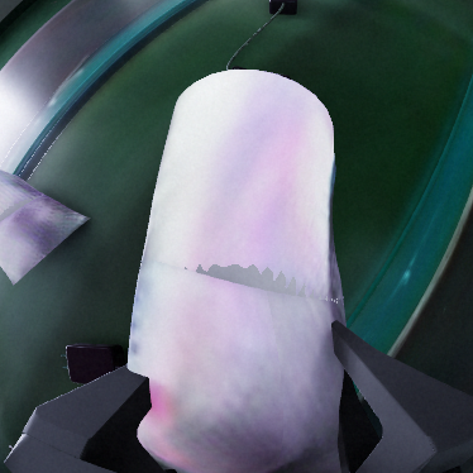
How far do you have to raise or lower the gripper, in its own frame, to point straight at the white twisted sheet at (3, 202)? [meters] Use a full sentence. In the gripper frame, the vertical correction needed to align with the white twisted sheet at (3, 202) is 0.036 m up.
What lateral correction lines the TCP up with the white twisted sheet at (3, 202)? [meters] Use a full sentence. The lateral offset of the white twisted sheet at (3, 202) from the gripper fingertips is 0.278 m to the left.
Can you tell how far the white twisted sheet at (3, 202) is from the camera? [meters] Use a full sentence. The distance from the camera to the white twisted sheet at (3, 202) is 0.192 m.
